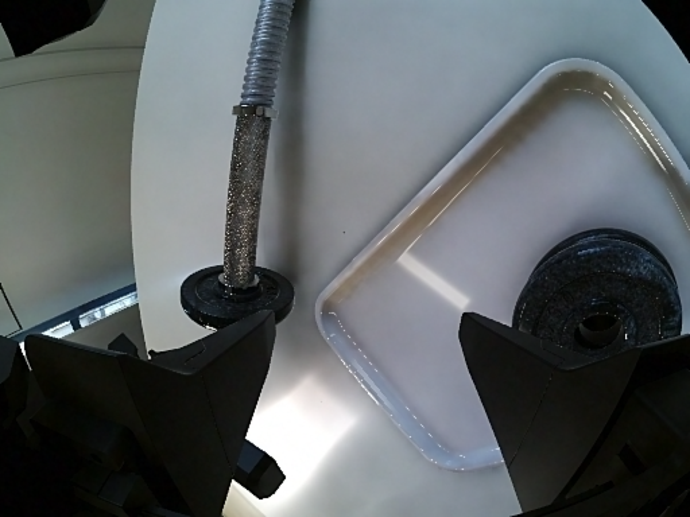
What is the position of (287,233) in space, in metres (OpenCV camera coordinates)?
(-0.047, -0.021, 0.259)

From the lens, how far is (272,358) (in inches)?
13.30

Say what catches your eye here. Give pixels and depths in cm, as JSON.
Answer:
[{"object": "silver dumbbell bar", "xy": [240, 212], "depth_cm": 21.3}]

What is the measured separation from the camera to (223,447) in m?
0.065

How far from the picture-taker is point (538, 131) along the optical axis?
0.129 meters

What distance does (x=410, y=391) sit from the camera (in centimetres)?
23.0

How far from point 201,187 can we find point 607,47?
0.365m

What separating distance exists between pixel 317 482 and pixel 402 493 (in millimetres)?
171

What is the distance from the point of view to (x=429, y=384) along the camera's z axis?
217 millimetres

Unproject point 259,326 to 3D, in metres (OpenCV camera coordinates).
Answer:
(-0.025, 0.020, 0.090)

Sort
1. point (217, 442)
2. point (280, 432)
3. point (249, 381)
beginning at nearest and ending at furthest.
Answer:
point (217, 442)
point (249, 381)
point (280, 432)

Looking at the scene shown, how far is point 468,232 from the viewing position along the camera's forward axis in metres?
0.169

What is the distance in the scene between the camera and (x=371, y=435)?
0.283 m

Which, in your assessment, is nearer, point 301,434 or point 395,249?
point 395,249

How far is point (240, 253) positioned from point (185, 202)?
0.609 feet

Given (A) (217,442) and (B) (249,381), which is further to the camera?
(B) (249,381)

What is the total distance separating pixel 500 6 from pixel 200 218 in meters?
0.345

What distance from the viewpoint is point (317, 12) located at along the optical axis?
177mm
